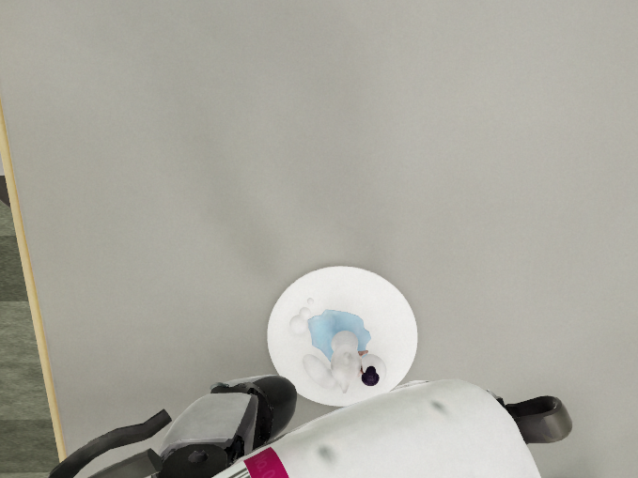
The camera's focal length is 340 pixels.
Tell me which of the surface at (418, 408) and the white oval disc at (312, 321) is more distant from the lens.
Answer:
The white oval disc at (312, 321), it's more distant.
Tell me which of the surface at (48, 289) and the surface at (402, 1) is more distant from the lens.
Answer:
The surface at (48, 289), it's more distant.
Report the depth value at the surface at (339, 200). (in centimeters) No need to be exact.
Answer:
Roughly 22 cm.
